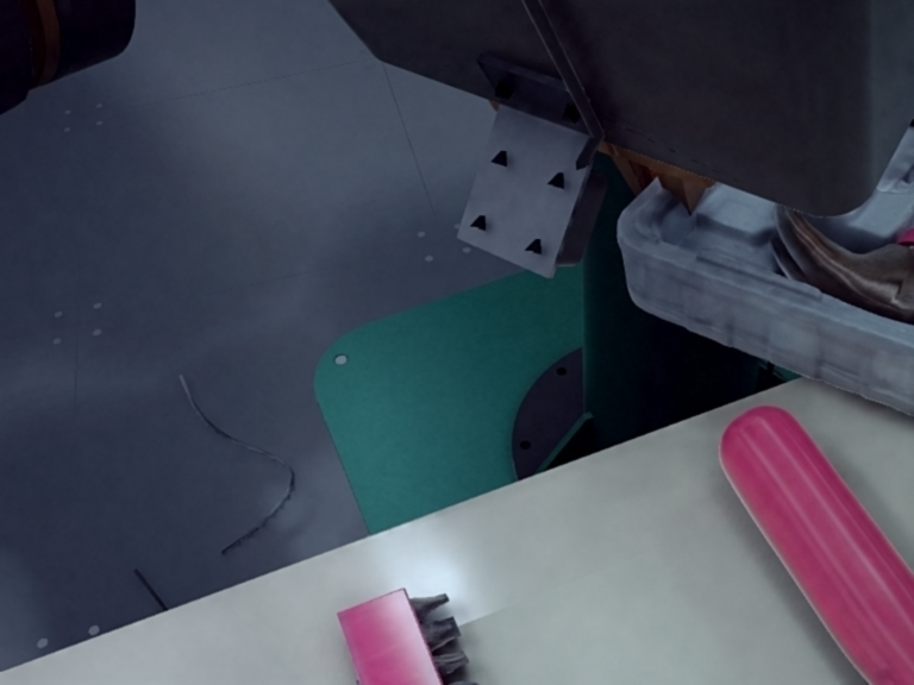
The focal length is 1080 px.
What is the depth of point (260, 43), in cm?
188.7
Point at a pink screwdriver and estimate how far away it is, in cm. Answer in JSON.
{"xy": [783, 489], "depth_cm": 23.5}
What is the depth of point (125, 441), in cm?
127.9
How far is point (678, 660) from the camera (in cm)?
23.4
